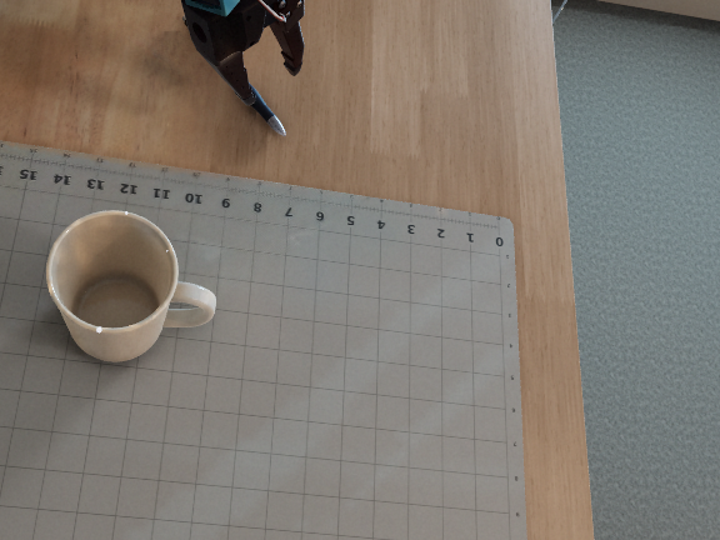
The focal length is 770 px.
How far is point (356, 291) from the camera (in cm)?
59.9
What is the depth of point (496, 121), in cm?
68.2
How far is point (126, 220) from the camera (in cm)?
48.6
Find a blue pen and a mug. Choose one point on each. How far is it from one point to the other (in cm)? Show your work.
Blue pen: at (278, 125), depth: about 63.0 cm
Mug: at (123, 319), depth: about 55.4 cm
Offset across the image: about 19.1 cm
Depth offset = 63.0 - 55.4 = 7.6 cm
Total distance = sqrt(offset across the image^2 + depth offset^2) = sqrt(19.1^2 + 7.6^2) = 20.6 cm
